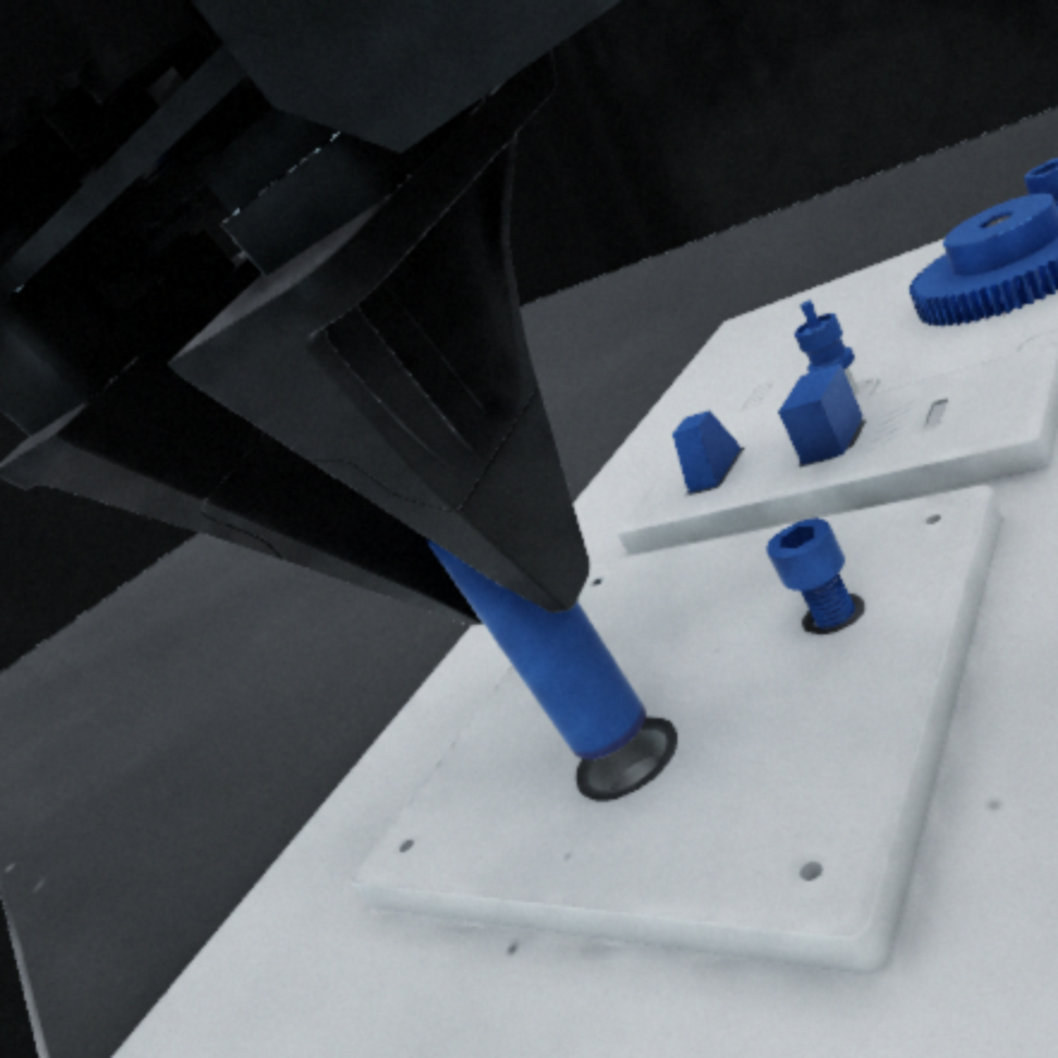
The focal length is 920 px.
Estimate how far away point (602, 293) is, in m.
0.744
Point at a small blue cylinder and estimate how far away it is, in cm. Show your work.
Pixel: (803, 551)
Edge pixels: (790, 524), (840, 623)
Size in the image = sqrt((840 - 790)**2 + (623 - 524)**2) = 111 px
True size ~ 2.1 cm
Distance = focal length * true size / size in the image = 920 * 2.1 / 111 = 17.4 cm
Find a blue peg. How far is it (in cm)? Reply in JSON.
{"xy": [551, 647], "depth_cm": 15.7}
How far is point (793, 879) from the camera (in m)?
0.132
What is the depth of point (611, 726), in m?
0.164
